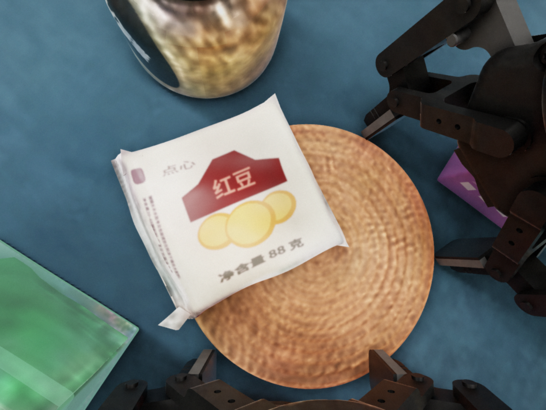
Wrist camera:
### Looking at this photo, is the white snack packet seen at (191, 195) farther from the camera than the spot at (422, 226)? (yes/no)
no

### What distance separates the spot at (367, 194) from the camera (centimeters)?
approximately 19.9 cm

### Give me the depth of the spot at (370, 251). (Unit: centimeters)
approximately 19.4 cm

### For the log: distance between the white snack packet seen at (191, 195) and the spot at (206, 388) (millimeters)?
approximately 80 mm

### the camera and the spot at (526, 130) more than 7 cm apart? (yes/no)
yes

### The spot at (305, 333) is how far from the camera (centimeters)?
approximately 18.2 cm

